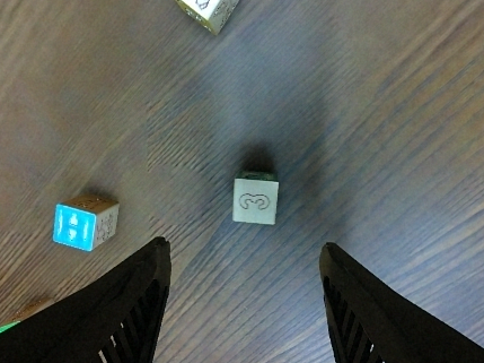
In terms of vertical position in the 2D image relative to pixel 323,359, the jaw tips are further up.
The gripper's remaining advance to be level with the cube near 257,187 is 7 centimeters.
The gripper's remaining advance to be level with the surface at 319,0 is 13 centimeters.
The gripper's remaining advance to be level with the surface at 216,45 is 13 centimeters.
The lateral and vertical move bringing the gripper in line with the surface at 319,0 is 5 centimeters to the right and 10 centimeters up.
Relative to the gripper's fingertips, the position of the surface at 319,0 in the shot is higher.
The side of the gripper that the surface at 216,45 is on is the left.
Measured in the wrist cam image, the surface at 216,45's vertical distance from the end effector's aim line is 7 centimeters up.
